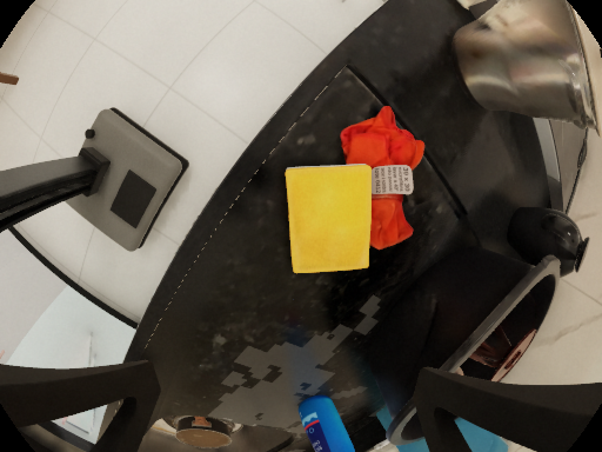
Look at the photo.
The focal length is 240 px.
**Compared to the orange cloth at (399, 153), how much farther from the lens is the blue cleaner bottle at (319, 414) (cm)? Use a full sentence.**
The depth of the blue cleaner bottle at (319, 414) exceeds that of the orange cloth at (399, 153) by 10.2 centimeters.

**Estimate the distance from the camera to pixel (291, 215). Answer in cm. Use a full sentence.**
Relative to the camera, pixel (291, 215) sits at a depth of 22.0 centimeters.

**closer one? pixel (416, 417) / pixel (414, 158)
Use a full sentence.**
When pixel (416, 417) and pixel (414, 158) are compared by distance to the camera, the closer is pixel (414, 158).

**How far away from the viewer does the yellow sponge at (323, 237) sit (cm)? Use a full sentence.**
The camera depth at the yellow sponge at (323, 237) is 22.7 centimeters.

